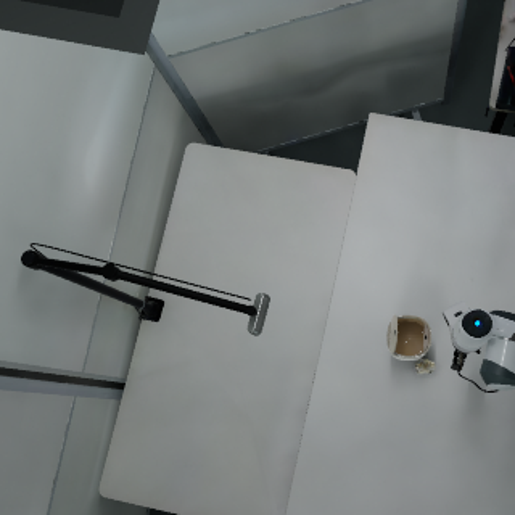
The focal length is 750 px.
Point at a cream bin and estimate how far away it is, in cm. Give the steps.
Location: (407, 341)
Opposite edges: (386, 337), (430, 337)
Span in pixels = 430 − 386 = 44 px
Actual span ≈ 13.6 cm
Distance from the camera = focal length × actual span ÷ span in pixels = 750 × 13.6 ÷ 44 = 231.8 cm
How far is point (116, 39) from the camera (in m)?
0.459
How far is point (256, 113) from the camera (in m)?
2.891
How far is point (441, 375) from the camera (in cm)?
237.4
